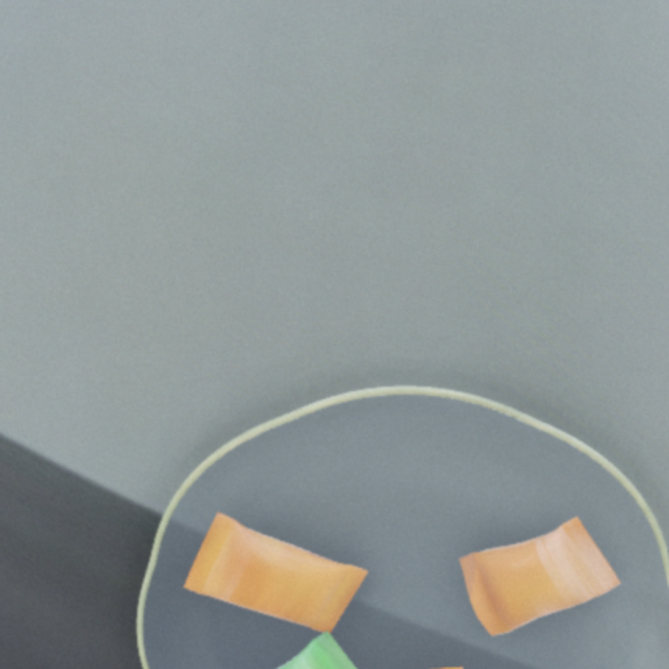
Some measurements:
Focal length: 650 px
(1) For the log: distance between point (624, 53) and point (152, 88) (cm)?
Solution: 13.4
(2) For the log: distance between point (234, 537) and point (283, 123) (cm)?
Solution: 11.3
(3) For the log: distance between point (21, 371) and point (607, 178) (cm)?
Solution: 18.4
(4) Let me know the depth of point (244, 134). I need it in cm.
Solution: 17.6
